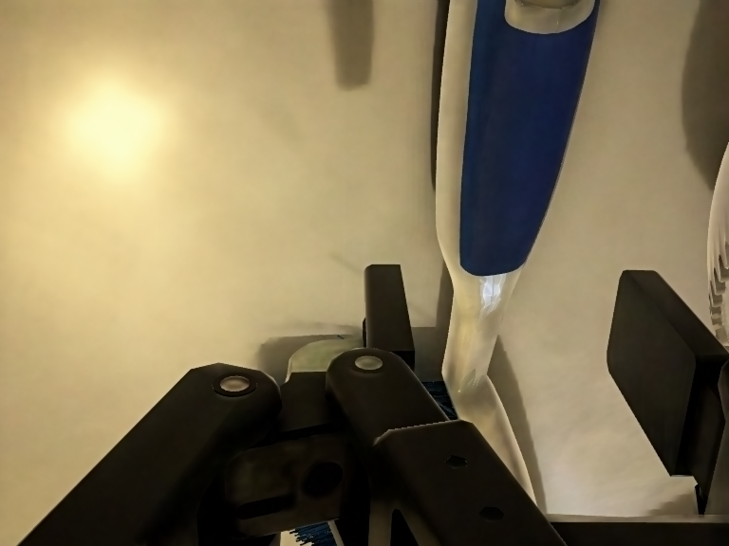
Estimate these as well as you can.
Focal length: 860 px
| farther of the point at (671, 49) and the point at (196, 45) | the point at (671, 49) |
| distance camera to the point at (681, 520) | 3.8 inches |
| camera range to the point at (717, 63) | 7.9 inches |
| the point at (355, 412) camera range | 4.3 inches |
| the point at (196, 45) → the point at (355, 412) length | 3.6 inches |
